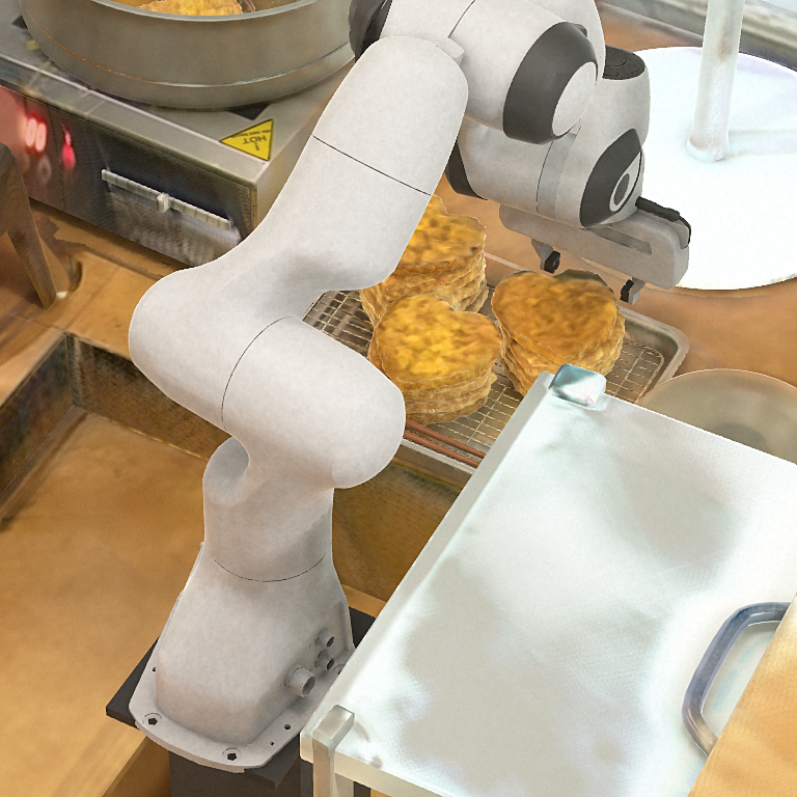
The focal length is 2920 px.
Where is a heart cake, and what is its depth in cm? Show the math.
Location: (588, 310)
Endpoints: (497, 318), (616, 315)
Size in pixels = √((616 - 497)² + (318 - 315)²) = 119 px
Real size ≈ 12.2 cm
Distance from the camera = focal length × real size / size in pixels = 2920 × 12.2 / 119 = 299.4 cm
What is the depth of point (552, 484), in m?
2.327
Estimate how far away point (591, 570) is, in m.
2.265
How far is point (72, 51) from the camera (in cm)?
303.0
